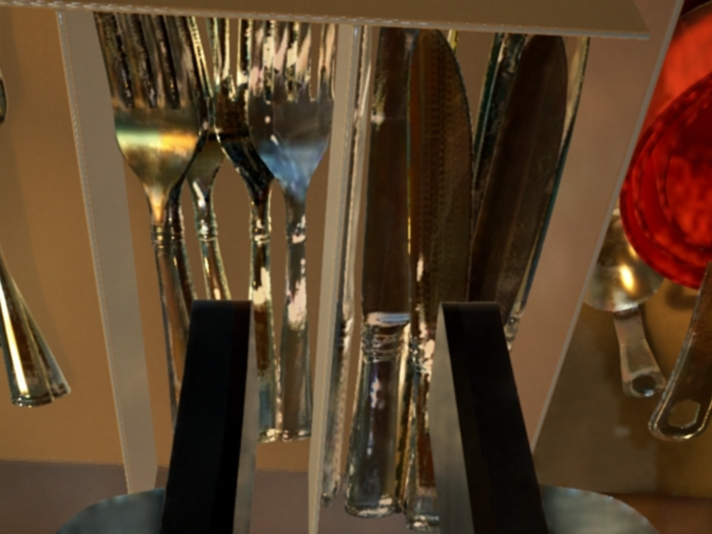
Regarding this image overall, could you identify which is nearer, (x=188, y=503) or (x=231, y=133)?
(x=188, y=503)

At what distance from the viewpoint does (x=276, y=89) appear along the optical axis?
0.28 meters

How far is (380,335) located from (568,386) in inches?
3.88

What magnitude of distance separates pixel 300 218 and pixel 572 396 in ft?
0.51

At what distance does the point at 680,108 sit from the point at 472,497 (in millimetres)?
176

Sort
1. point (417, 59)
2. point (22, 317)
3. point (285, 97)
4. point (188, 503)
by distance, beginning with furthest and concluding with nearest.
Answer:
point (22, 317) > point (285, 97) > point (417, 59) > point (188, 503)

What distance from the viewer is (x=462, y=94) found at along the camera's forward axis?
0.858ft

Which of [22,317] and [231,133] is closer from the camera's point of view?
[231,133]

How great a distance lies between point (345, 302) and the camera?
326 mm

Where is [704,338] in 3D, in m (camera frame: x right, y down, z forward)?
(0.103, 0.021, 0.285)

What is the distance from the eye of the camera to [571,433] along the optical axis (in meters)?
0.41

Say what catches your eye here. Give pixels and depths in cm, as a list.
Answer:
- dinner fork (167, 156): 28.9 cm
- table knife (491, 265): 31.2 cm

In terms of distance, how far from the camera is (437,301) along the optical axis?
0.31 meters

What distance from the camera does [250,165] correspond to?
294 mm

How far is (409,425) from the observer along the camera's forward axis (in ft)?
1.20

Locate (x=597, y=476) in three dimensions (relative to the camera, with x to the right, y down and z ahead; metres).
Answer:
(0.108, 0.094, 0.428)

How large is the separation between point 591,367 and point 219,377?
297 mm

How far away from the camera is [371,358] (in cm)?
33.8
